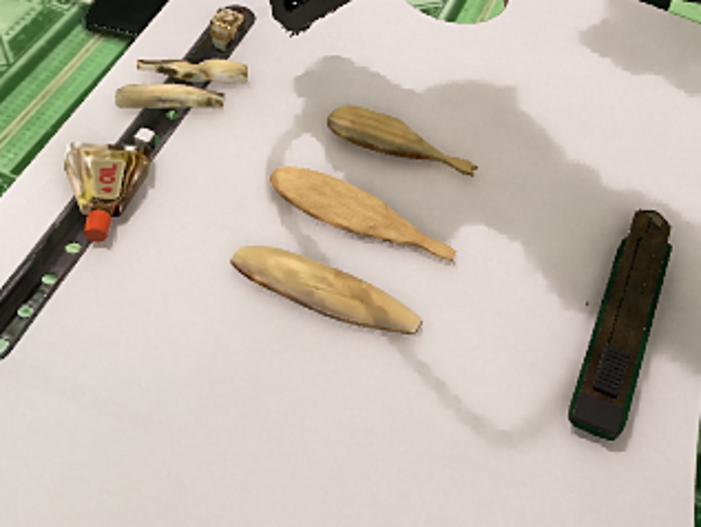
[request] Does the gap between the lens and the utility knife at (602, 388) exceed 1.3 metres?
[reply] No.
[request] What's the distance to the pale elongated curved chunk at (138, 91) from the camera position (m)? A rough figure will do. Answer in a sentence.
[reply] It's about 0.63 metres away.
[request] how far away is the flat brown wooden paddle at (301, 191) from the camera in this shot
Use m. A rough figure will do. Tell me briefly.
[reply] About 0.61 metres from the camera.
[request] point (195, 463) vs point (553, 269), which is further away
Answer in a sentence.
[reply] The more distant is point (553, 269).
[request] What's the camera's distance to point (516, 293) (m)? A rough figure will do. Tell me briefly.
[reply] Somewhere near 0.60 metres.
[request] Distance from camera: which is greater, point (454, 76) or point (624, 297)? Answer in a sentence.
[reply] The more distant is point (454, 76).
